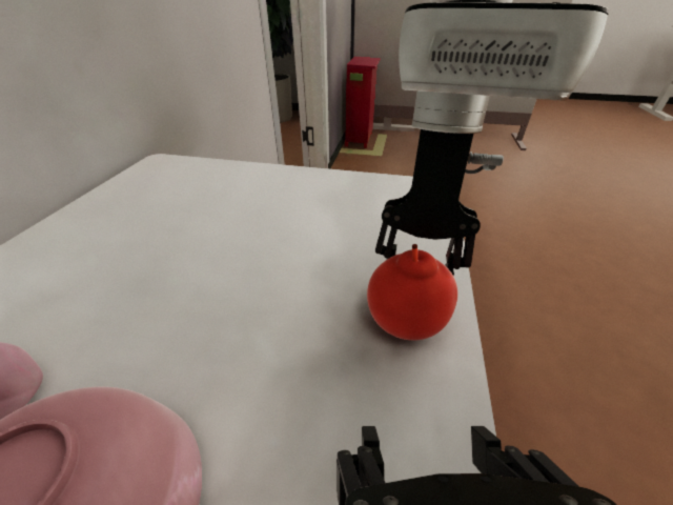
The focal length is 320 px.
**Question:** Quick one: depth of the red round toy @ (404, 290)?
**Answer:** 0.274 m

**Question:** Quick check: how far is the red round toy @ (404, 290) from point (341, 502)?
**Answer:** 0.165 m

**Question:** Can you estimate how far point (215, 243) is from point (528, 379)?
**Answer:** 1.110 m

**Question:** Okay, point (215, 243) versus point (175, 186): which one's closer to the camera?
**Answer:** Point (215, 243)

**Question:** Less than 2 m from the camera: is that where point (528, 379) is? Answer yes or no.
**Answer:** Yes

